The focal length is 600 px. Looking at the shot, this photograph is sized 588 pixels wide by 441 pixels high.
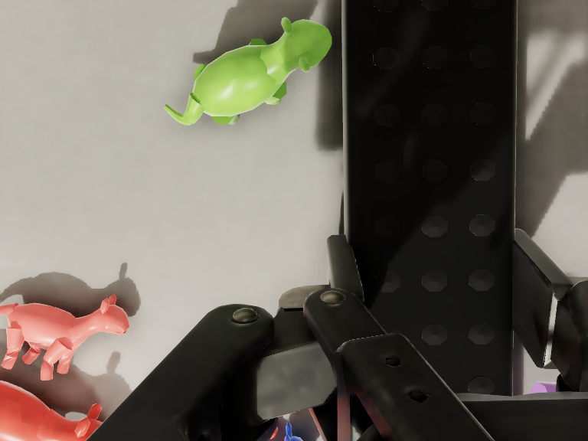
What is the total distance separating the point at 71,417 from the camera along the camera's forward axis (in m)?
0.184

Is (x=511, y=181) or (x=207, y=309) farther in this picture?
(x=207, y=309)

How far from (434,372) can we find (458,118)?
79 millimetres

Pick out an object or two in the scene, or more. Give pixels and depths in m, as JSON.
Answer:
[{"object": "small toy animal", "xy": [243, 78], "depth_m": 0.146}]

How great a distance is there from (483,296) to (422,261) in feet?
0.060

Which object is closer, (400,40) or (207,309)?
(400,40)

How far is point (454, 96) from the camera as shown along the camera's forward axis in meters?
0.149

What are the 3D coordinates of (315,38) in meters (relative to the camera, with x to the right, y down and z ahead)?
(0.005, -0.042, 0.139)

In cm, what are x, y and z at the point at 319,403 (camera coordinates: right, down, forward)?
(0.5, 3.8, 12.3)

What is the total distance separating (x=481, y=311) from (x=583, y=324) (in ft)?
0.143

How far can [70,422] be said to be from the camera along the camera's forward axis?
17.5 cm

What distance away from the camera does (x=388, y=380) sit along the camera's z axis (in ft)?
0.291

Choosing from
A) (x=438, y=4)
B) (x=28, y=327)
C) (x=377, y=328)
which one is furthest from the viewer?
(x=28, y=327)

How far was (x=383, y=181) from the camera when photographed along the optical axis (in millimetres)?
151

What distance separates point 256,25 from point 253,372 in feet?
0.331

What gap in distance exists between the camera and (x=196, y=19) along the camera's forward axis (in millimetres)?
170

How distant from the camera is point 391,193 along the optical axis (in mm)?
151

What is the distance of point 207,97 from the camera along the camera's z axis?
0.149 m
